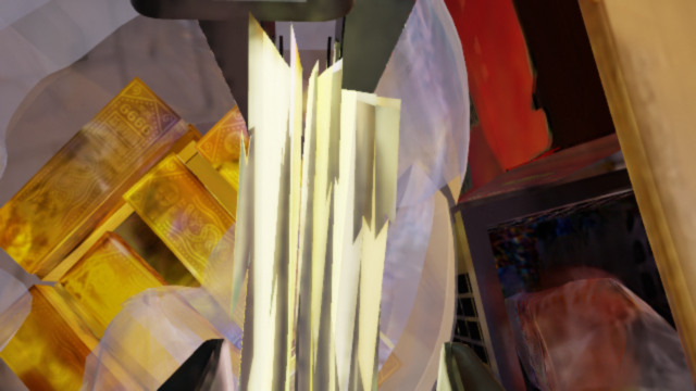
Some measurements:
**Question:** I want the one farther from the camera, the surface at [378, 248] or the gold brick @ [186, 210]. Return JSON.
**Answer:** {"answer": "gold brick @ [186, 210]"}

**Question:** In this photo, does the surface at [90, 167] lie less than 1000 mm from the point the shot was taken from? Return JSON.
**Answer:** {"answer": true}

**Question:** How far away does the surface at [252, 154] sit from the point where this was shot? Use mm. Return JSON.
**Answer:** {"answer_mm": 97}

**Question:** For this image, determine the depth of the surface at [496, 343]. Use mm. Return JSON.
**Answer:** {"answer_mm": 552}

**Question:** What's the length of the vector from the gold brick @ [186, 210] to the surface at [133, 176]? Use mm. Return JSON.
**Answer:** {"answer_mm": 69}

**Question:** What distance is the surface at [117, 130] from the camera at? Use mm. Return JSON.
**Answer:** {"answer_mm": 590}

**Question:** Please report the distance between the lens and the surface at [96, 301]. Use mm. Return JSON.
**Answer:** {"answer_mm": 569}

